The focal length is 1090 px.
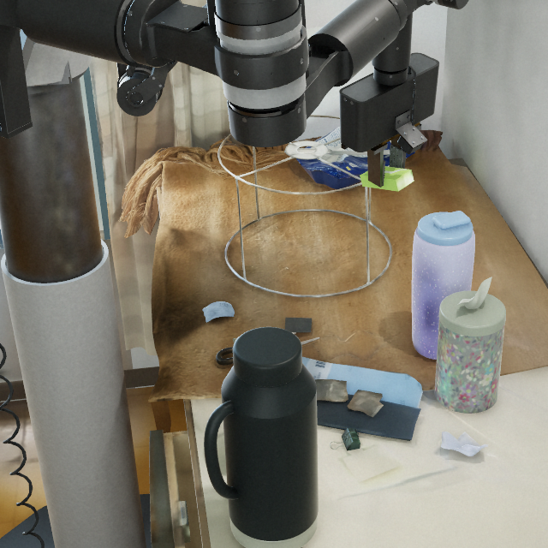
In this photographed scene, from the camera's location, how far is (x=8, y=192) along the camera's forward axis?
1.69m

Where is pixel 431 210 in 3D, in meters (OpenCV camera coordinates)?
(0.314, -0.127, 2.163)

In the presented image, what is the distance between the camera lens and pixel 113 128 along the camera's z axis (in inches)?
95.62

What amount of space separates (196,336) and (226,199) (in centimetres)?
47.8

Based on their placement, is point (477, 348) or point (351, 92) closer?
point (351, 92)

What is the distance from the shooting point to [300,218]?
84.62 inches

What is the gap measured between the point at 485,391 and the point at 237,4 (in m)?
0.86

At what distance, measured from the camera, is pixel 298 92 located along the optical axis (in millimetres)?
1003

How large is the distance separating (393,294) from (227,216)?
16.74 inches

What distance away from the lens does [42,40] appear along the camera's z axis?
110.4cm

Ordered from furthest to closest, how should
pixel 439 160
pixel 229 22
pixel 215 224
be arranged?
pixel 439 160
pixel 215 224
pixel 229 22

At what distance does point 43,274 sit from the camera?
5.752 ft

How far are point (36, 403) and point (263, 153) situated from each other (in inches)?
30.51

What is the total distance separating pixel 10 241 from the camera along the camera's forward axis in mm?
1743

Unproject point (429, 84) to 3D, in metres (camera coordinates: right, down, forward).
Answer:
(0.199, -0.242, 1.390)

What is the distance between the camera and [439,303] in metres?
1.67

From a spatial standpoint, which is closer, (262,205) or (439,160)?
(262,205)

